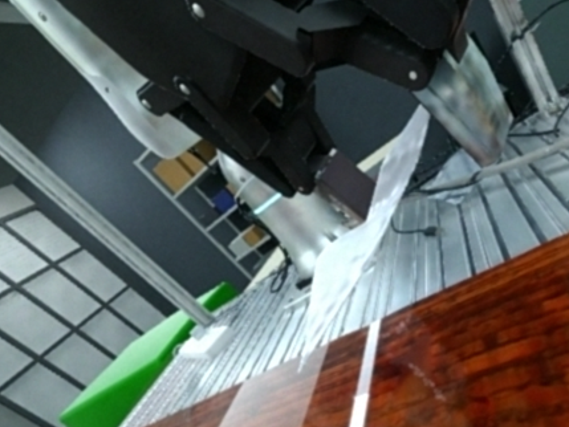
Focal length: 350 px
For the white tissue at 402,162 and the surface at 174,153, whose distance to the camera is larger?
the surface at 174,153
For the white power strip at 202,342 and the surface at 502,273, whose distance to the camera is larger?
the white power strip at 202,342
For the surface at 532,267 and the surface at 377,190, whose distance to the camera is larger?
the surface at 532,267
For the surface at 405,142 and the surface at 390,73, whose distance to the camera is larger?
the surface at 405,142
please estimate depth for the surface at 366,23
100 mm
